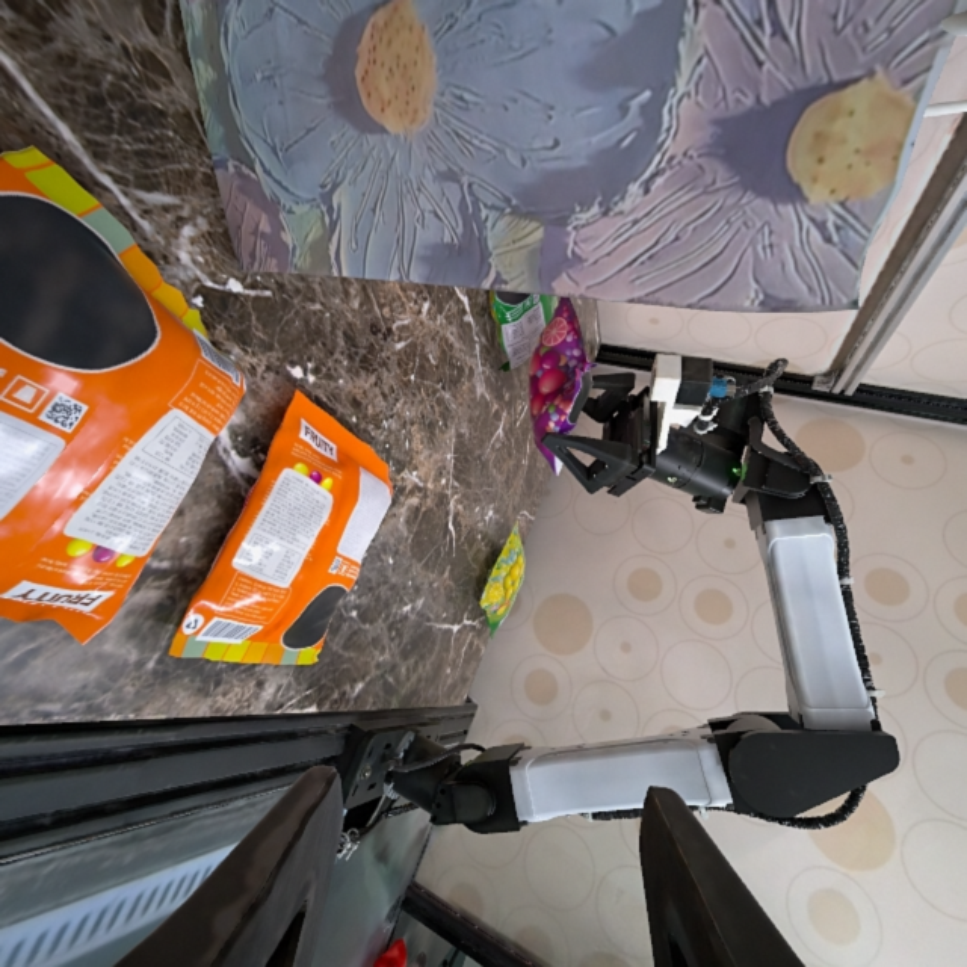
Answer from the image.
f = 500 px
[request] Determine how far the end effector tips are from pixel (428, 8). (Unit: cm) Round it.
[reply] 22
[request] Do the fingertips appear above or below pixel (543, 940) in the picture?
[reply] Above.
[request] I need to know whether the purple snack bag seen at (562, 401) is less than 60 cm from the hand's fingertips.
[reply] Yes.
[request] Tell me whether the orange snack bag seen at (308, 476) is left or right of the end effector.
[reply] left
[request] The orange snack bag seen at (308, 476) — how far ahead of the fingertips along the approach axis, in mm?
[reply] 214
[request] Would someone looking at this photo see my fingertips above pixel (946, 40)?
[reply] No.
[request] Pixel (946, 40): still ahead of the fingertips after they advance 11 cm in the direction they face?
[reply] No.
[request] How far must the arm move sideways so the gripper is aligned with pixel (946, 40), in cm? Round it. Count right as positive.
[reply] +10
